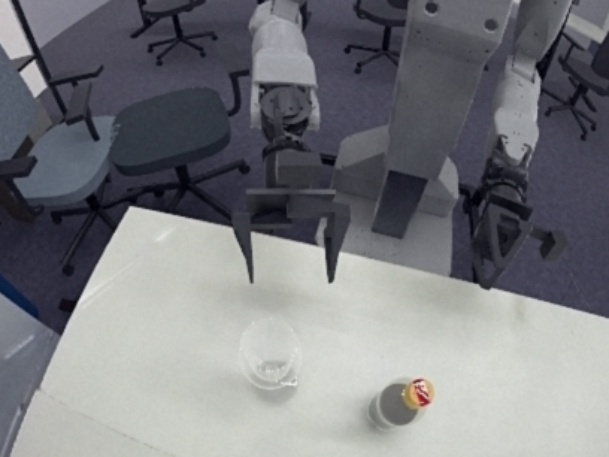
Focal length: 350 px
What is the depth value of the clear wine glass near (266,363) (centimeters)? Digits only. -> 40.4
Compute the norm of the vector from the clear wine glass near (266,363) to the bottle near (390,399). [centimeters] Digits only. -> 15.4
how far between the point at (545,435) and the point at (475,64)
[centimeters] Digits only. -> 73.4
